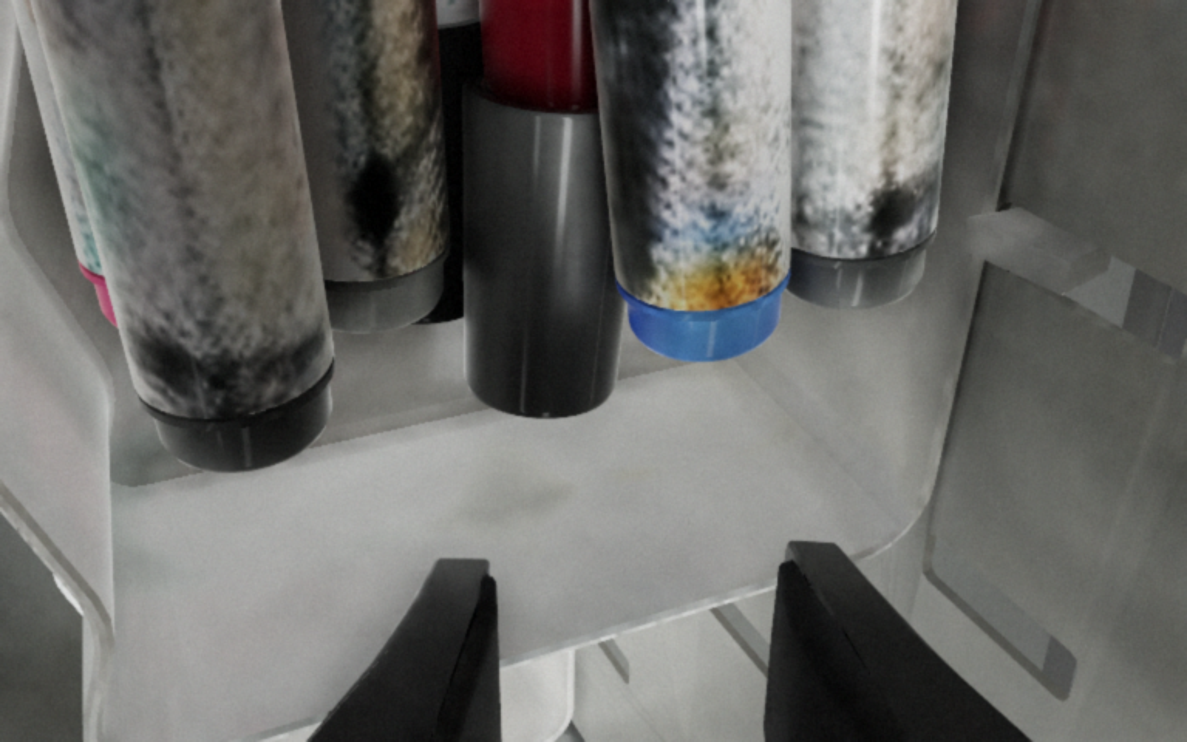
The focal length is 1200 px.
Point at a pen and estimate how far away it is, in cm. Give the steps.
Location: (673, 91)
Edge pixels: (605, 180), (790, 180)
Size in pixels = 790 - 605 = 185 px
Actual size ~ 1.4 cm
Depth = focal length * actual size / size in pixels = 1200 * 1.4 / 185 = 9.1 cm
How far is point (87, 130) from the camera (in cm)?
7.4
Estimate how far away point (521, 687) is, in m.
0.267
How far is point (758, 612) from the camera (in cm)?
17.3
